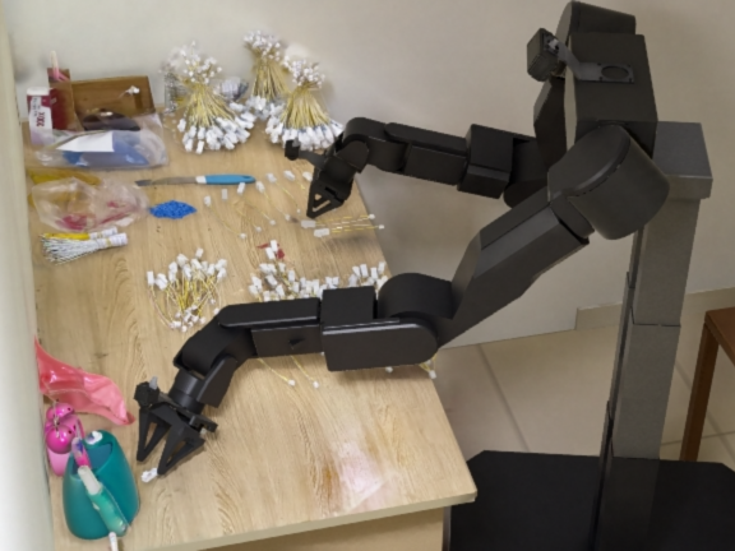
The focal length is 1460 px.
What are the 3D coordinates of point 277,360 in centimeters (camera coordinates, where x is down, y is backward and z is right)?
(13.7, -236.1, -14.5)

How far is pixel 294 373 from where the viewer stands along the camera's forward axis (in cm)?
233.6

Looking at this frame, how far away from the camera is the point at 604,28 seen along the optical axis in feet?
7.313

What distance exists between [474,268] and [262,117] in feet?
3.271

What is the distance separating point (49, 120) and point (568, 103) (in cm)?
115.6

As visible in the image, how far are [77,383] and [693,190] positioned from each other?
95.5 centimetres

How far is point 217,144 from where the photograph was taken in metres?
2.861

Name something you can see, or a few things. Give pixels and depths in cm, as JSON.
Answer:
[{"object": "blue-handled utensil", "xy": [165, 180], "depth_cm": 278.0}, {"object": "wire bundles", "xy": [206, 117], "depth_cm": 289.4}]

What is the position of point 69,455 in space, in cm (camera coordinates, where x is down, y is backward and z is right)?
(24.9, -202.6, -41.1)

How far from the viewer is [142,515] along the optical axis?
2085mm

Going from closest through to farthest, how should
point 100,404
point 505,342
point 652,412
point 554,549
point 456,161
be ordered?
point 100,404, point 652,412, point 456,161, point 554,549, point 505,342

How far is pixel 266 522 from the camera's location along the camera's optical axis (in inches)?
81.67

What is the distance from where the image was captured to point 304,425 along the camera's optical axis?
7.339 feet

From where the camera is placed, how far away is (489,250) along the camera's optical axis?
2011 mm

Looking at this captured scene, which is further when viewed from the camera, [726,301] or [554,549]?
[726,301]

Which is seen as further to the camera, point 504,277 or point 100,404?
point 100,404

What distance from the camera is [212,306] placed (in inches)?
97.39

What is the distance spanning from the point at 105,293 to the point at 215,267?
0.192m
